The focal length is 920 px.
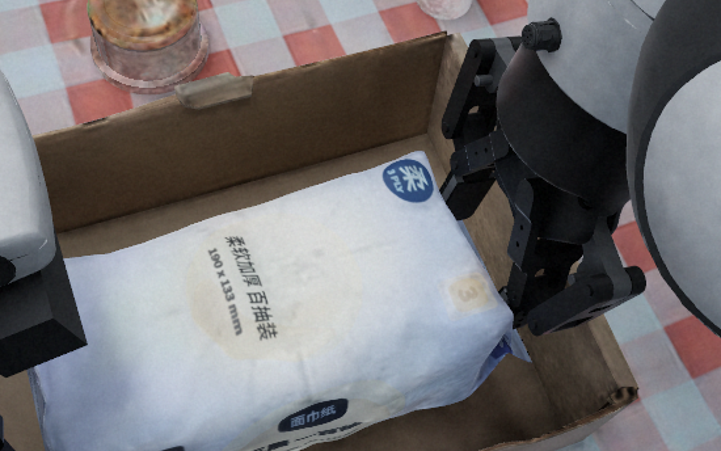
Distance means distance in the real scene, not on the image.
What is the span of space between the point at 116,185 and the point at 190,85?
8.8cm

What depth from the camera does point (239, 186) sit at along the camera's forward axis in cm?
64.5

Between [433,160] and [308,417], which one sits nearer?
[308,417]

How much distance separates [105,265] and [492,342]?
18.0 cm

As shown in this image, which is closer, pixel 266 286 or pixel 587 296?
pixel 587 296

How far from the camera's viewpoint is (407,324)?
0.41 meters

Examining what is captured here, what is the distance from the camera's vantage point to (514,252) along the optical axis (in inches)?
15.85

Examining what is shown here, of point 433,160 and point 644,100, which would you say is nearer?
point 644,100

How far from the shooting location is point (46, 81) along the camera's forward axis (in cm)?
67.7

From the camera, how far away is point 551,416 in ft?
1.91

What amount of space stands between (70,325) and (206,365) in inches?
5.16

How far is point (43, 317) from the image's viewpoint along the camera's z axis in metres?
0.26

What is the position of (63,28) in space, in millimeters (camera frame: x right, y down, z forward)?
(-221, -147, 701)

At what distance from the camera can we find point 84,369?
1.302 ft

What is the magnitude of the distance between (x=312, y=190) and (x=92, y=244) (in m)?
0.23

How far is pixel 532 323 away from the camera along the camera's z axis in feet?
1.33

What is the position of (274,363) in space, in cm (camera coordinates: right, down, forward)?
(-3.7, 5.9, 39.5)
